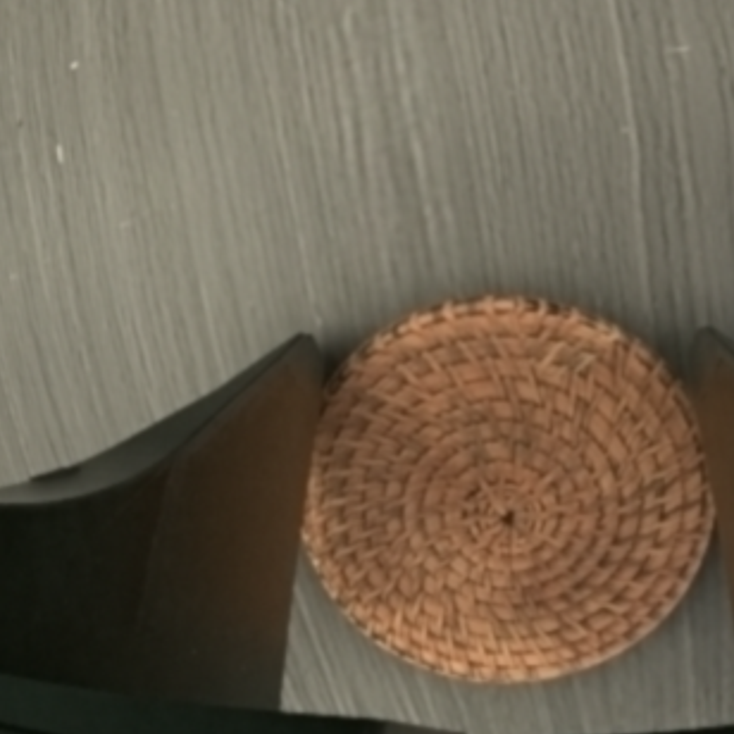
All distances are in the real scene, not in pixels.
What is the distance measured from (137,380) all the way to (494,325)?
0.088 m

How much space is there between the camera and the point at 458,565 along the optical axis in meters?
0.158

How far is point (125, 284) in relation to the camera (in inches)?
6.53

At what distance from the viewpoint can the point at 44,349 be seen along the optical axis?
175 mm

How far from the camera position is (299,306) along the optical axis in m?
0.158

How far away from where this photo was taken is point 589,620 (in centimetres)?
15.5

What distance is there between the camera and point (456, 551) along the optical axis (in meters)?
0.157

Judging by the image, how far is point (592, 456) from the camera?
14.6cm

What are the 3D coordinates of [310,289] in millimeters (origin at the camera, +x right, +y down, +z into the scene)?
(-13, -17, 157)

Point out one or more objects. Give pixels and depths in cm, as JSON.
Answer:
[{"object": "woven coaster", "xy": [546, 423], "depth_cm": 14.6}]

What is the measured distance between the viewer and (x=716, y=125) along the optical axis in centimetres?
13.2

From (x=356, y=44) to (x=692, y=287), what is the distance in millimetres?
90

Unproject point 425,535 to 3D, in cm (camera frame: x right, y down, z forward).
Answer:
(1.3, 3.8, 15.7)

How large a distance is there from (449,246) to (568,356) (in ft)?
0.112

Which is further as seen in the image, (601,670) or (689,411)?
(601,670)

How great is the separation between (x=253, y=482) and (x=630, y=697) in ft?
0.395

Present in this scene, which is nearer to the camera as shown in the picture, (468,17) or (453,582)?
(468,17)
